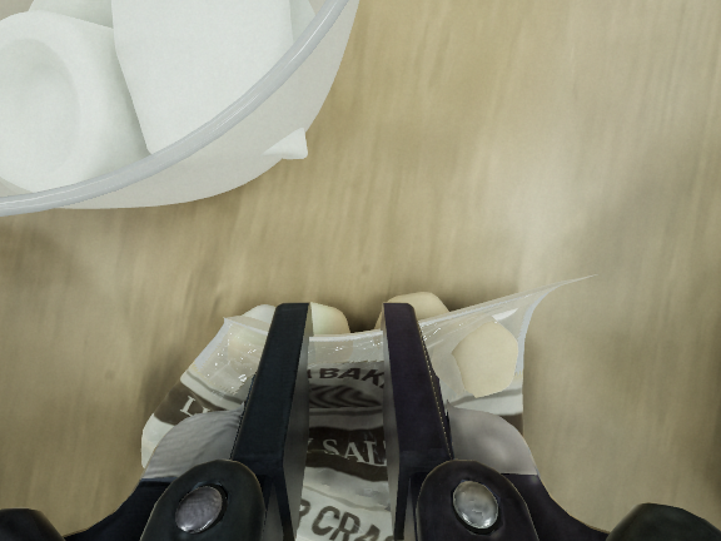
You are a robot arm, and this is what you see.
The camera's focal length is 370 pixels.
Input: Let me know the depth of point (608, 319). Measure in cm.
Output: 10.2 cm
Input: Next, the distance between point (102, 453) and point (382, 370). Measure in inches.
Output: 3.3 in
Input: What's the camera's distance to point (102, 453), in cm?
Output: 10.0 cm
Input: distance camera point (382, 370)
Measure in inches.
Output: 2.9 in
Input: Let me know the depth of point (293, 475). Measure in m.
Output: 0.055 m
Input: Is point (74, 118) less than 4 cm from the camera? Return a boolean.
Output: False
